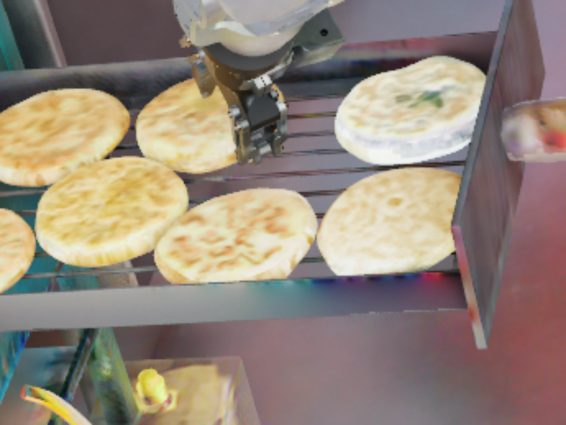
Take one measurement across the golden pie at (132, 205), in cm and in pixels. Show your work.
Physical span ≈ 11.7 cm
Endpoints: (36, 230), (186, 192)
Span in the image = √((186 − 36)² + (230 − 192)²) = 155 px
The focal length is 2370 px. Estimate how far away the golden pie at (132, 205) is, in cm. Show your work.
Distance from the camera = focal length × physical span ÷ span in the image = 2370 × 11.7 ÷ 155 = 178.9 cm
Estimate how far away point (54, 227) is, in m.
1.784
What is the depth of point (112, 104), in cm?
190.8
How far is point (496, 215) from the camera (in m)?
1.691
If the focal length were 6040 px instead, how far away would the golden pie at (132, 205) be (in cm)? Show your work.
Distance from the camera = focal length × physical span ÷ span in the image = 6040 × 11.7 ÷ 155 = 455.9 cm
